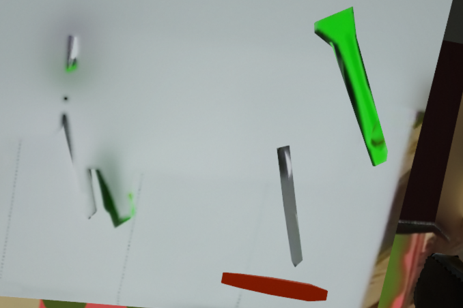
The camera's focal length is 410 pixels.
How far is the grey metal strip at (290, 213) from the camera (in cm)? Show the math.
True size ≈ 9.4 cm
Opposite edges: (283, 146), (296, 265)
Size in the image = √((296 - 283)² + (265 - 146)²) = 120 px
Depth = focal length · true size / size in the image = 410 · 9.4 / 120 = 32.1 cm
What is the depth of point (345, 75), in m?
0.311
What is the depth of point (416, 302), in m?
0.086
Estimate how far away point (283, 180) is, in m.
0.316
